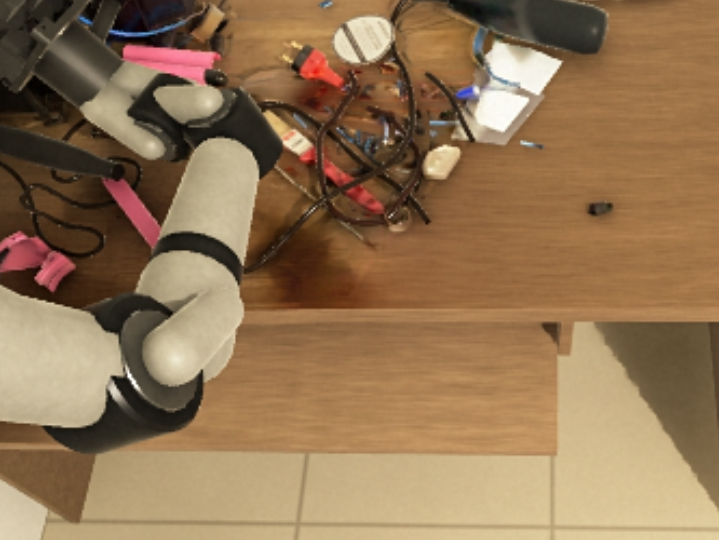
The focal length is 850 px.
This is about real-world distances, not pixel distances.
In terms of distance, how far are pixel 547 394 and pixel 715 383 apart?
0.80 m

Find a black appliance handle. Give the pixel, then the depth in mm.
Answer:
(476,3), 1001 mm

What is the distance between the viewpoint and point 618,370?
156.3cm

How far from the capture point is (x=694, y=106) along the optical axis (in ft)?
3.03

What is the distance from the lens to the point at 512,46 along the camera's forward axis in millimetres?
1009

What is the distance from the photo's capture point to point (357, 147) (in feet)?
3.16

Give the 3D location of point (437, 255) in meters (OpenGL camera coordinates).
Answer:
(0.081, 0.014, -0.868)

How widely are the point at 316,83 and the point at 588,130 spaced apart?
1.017 feet

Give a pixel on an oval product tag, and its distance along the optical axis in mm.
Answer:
(376, 37), 1037 mm

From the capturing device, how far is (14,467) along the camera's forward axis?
1.41 metres

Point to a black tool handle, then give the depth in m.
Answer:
[70,154], 0.959 m

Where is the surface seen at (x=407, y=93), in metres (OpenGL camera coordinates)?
(0.059, 0.192, -0.996)

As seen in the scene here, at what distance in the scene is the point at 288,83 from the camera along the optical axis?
1.03 m

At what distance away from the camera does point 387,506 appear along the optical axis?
4.904 feet

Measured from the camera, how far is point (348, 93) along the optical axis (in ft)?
3.26
